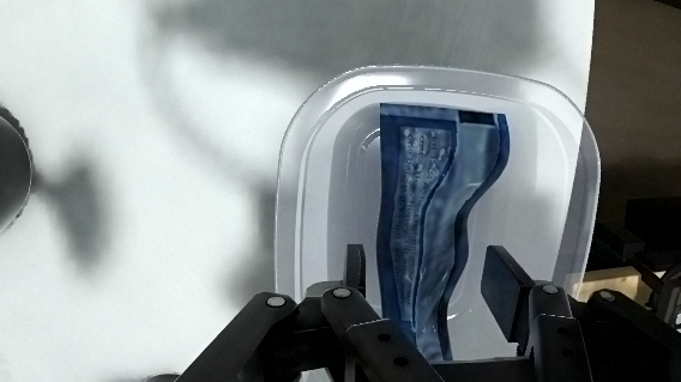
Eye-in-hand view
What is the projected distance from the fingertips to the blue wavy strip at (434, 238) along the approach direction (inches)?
0.6 in forward.
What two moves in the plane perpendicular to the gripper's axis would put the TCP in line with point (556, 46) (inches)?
Move 2.9 in right and 3.6 in up.
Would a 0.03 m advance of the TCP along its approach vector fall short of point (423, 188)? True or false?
False.
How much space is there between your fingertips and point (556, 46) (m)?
0.126 m in a straight line.
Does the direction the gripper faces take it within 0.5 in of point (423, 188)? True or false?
False.
